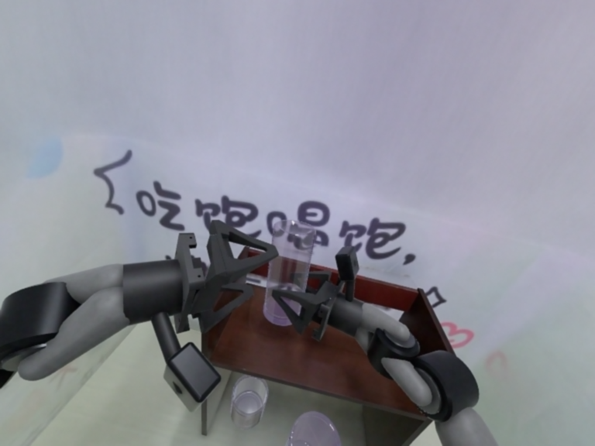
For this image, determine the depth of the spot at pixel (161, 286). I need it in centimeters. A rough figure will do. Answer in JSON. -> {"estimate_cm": 21}
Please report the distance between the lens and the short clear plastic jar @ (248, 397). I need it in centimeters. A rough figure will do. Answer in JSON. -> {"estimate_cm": 51}
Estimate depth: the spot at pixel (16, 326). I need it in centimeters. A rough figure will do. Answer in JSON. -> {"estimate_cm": 17}
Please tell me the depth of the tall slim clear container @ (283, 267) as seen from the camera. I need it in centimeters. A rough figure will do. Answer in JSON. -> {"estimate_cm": 36}
